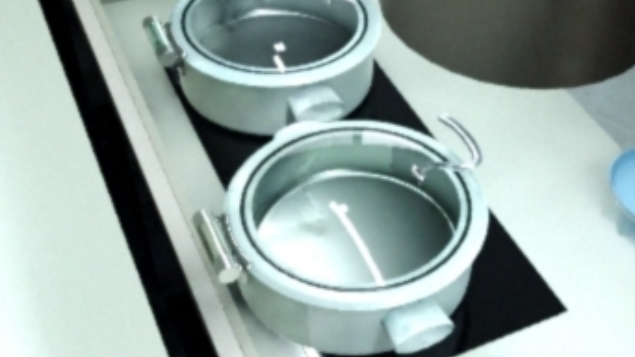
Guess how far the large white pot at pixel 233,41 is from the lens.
approximately 135cm
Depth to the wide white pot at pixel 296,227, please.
approximately 106cm
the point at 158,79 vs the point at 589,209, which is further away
the point at 158,79
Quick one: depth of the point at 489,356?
approximately 107cm
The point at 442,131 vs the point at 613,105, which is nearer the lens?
the point at 442,131
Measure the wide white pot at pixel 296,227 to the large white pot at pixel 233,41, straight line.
approximately 41cm
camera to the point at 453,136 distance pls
approximately 138cm
